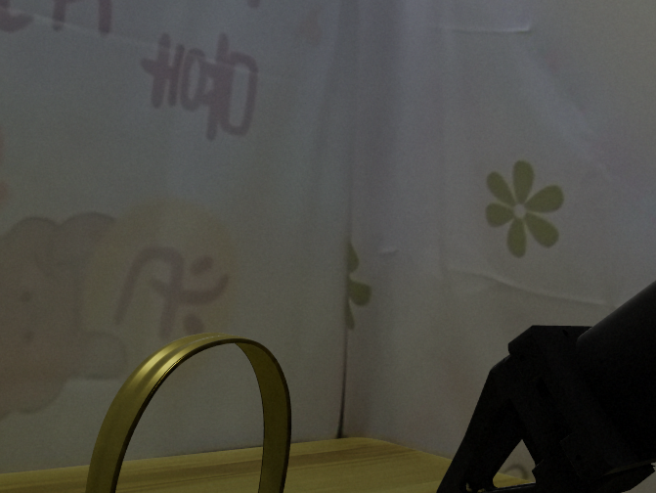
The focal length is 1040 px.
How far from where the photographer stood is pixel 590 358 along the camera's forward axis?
42.9 centimetres

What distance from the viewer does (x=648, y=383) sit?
0.411 meters

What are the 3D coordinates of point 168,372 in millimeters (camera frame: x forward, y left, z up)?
(415, 61, -48)

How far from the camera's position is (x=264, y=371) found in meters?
0.478

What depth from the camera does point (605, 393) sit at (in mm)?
421

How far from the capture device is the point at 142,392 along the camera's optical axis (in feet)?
1.345

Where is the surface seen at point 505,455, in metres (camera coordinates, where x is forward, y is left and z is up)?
(0.495, -0.085, -0.099)

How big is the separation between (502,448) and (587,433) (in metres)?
0.096

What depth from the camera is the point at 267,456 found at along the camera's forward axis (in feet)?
1.609

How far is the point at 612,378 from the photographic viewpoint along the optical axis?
419mm

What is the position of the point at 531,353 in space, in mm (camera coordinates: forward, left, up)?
(418, -83, -43)

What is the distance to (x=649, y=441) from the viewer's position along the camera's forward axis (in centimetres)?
42.5

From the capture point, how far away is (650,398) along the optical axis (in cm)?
41.2
